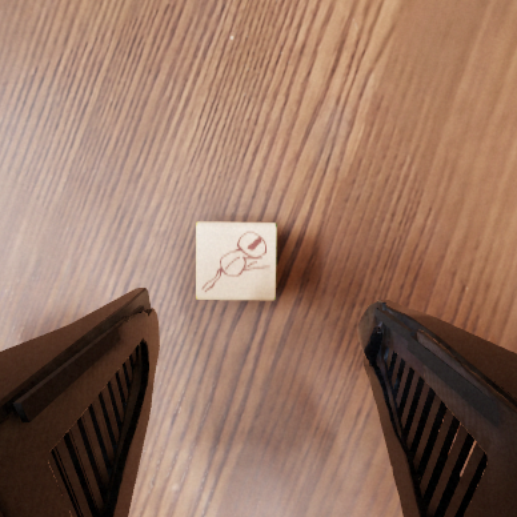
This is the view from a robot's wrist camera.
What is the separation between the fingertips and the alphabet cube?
About 45 millimeters.
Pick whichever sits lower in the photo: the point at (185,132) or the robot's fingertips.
The robot's fingertips.
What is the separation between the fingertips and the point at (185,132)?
About 104 millimeters.
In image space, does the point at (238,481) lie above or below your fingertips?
Below.
